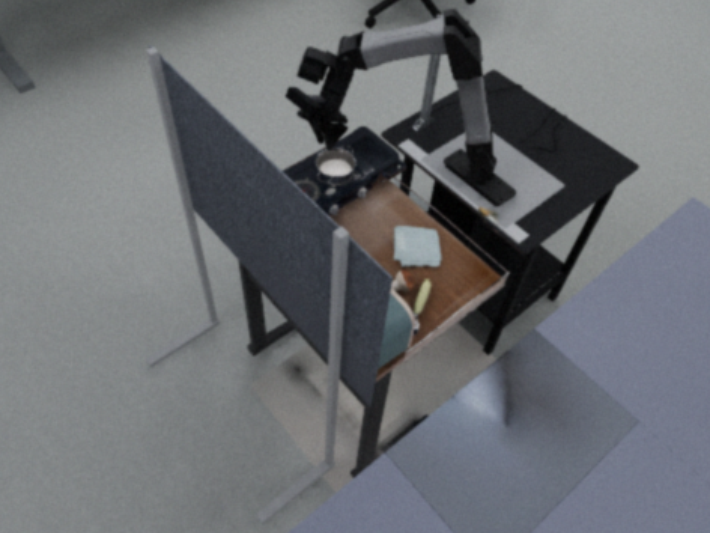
Query: Am I right that the light blue cloth at x=424, y=252 is closer to the camera than point x=709, y=160, or not? Write 1 for yes and 0 for no.
Result: 1
Query: Distance of point x=270, y=148 from the lens, in meters? Number only.
Result: 2.69
Query: Is point x=157, y=327 more remote from the camera than point x=474, y=273? Write 1 for yes and 0 for no.
Result: 1
Query: I'd like to know the distance between point x=230, y=118 and the light blue cloth at x=424, y=252. In meters, please. Number only.
Result: 1.56
